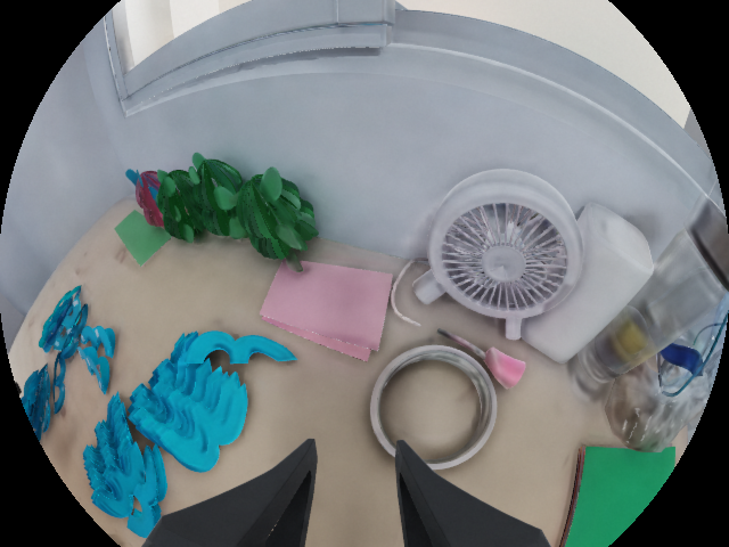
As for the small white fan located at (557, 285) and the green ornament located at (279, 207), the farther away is the green ornament.
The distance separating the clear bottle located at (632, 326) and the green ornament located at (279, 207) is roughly thirty-two centimetres.
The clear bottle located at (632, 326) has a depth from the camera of eleven centimetres.
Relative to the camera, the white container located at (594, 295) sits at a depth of fourteen centimetres.
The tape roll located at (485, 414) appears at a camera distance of fifteen centimetres.
